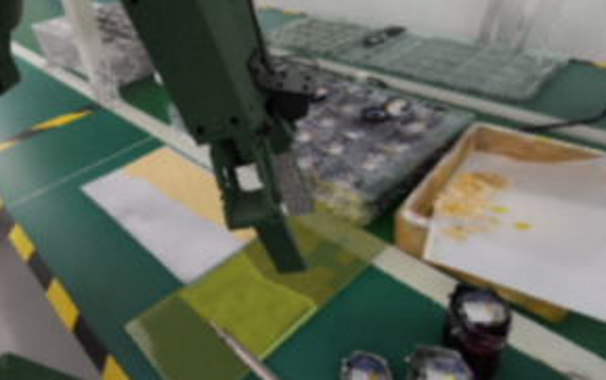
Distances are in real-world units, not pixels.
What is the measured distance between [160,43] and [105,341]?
1.138 ft

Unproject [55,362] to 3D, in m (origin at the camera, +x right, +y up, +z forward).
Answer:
(-0.779, -0.525, 1.159)

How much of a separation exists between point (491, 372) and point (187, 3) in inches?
14.77

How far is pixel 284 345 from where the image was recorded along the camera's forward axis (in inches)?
16.47

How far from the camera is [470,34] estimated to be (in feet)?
3.610

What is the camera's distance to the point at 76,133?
76.3 cm

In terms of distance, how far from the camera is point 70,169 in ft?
2.181

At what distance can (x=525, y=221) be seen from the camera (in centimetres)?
49.2

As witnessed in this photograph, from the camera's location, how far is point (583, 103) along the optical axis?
81.6 centimetres

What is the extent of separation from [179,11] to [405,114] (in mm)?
567

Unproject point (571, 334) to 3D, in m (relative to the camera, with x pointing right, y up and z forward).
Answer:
(0.252, -0.139, 0.443)

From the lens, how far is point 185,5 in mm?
193

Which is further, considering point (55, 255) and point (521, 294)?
point (55, 255)

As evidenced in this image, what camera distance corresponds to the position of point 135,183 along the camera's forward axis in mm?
627

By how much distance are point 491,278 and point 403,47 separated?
788 mm

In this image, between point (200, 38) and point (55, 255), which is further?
point (55, 255)
